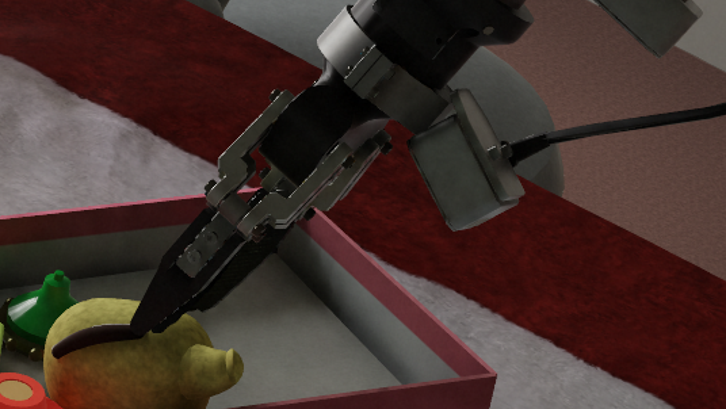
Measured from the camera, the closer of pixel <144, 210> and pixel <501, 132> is pixel <144, 210>.
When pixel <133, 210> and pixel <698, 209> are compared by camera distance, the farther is pixel <698, 209>.
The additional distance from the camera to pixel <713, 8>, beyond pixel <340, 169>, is 180 centimetres.
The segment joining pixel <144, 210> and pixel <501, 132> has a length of 90 centimetres.
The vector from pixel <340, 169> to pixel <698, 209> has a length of 160 centimetres.
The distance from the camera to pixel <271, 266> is 156 centimetres.
